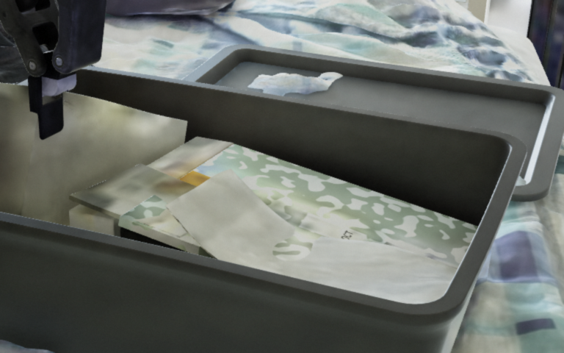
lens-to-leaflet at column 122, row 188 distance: 23 inches
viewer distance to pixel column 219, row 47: 46 inches
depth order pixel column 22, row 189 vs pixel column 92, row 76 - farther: Pixel column 92, row 76
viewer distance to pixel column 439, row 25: 50 inches
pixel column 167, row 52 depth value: 45 inches
